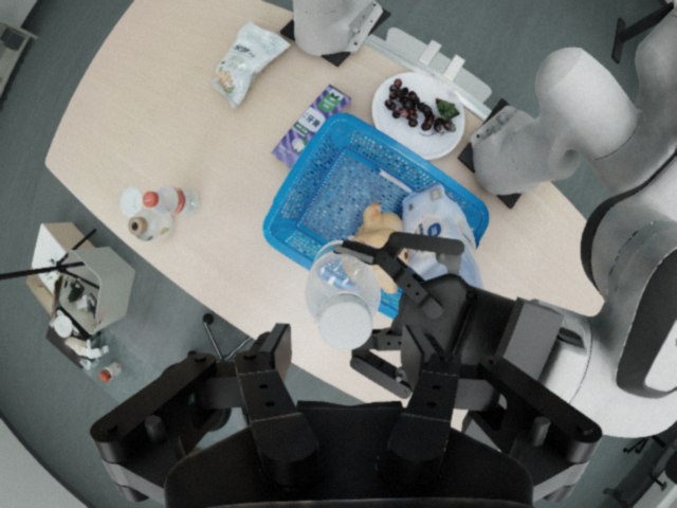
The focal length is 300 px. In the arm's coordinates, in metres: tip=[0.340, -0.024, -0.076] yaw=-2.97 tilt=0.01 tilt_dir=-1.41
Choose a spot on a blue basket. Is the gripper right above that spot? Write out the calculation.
Blue basket: at (278, 230)
Spot straight below the gripper: (346, 328)
Gap right in the image ~ -0.120 m
Gap up in the image ~ 0.040 m
Image right, in the arm's axes = (cos(yaw), sin(yaw)) = (cos(-2.97), sin(-2.97)) = (-0.985, -0.171)
Image up, in the arm's axes = (-sin(yaw), cos(yaw)) = (0.171, -0.985)
Move = gap right * image right + gap up * image up = -0.120 * (-0.985, -0.171) + 0.040 * (0.171, -0.985) = (0.125, -0.019) m
Target = tip + move = (0.340, -0.024) + (0.125, -0.019) = (0.465, -0.043) m
Distance to move = sqrt(0.125**2 + (-0.019)**2) = 0.126 m
Lined up (within 0.02 m)? 0.126 >= 0.02, so no
